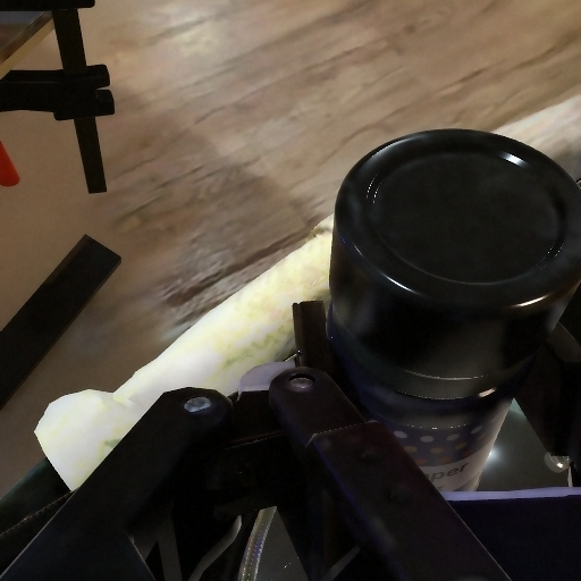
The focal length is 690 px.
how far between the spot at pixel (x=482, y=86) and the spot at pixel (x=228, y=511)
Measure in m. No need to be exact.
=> 1.7
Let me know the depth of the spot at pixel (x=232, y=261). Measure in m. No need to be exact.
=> 1.3
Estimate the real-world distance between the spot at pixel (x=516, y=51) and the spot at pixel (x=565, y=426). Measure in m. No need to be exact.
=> 1.8
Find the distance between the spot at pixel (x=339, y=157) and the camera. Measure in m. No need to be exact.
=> 1.5
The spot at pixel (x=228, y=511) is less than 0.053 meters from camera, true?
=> nope
